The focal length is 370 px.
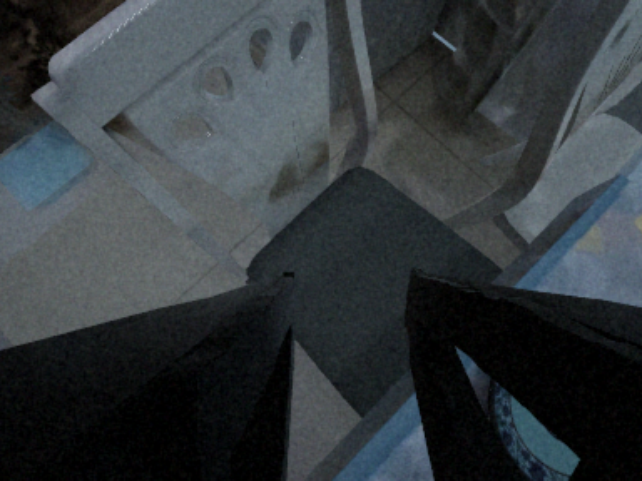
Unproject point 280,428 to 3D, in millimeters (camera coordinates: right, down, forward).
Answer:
(-7, 34, 67)

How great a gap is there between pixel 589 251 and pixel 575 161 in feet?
1.55

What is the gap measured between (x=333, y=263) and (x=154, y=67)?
1.570ft

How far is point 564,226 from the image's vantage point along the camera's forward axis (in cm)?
47.4

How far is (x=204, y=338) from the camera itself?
33 millimetres

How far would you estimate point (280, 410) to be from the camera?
70 mm

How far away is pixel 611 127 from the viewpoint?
0.83 m

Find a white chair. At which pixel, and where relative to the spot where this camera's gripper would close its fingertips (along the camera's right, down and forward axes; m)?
[353,224], offset (0.060, -0.046, 0.671)

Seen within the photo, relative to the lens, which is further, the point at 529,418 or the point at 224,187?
the point at 224,187

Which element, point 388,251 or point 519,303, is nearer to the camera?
point 519,303

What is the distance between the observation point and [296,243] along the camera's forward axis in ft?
2.46

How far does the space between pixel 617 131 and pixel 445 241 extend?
477mm

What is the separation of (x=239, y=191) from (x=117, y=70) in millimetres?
260

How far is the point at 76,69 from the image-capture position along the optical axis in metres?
0.31

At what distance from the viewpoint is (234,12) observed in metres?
0.38

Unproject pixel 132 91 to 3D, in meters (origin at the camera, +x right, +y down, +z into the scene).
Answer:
(-0.179, -0.142, 0.354)

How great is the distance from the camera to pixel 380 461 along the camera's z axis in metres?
0.39

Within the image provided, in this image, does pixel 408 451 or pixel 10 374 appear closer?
pixel 10 374
